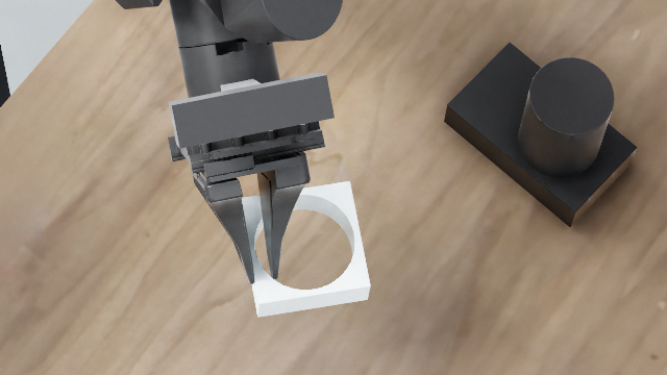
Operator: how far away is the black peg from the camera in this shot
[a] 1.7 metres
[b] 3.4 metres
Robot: a
